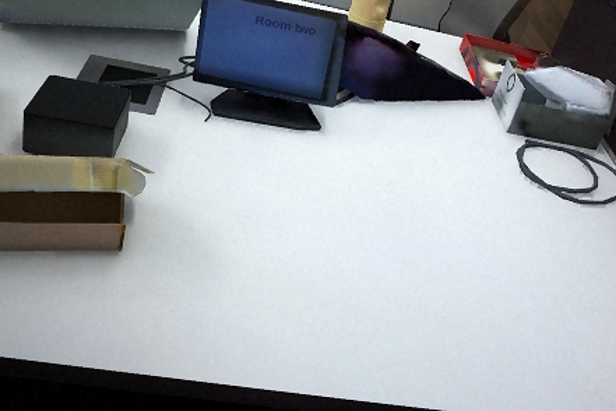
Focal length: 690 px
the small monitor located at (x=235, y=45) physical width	0.25 meters
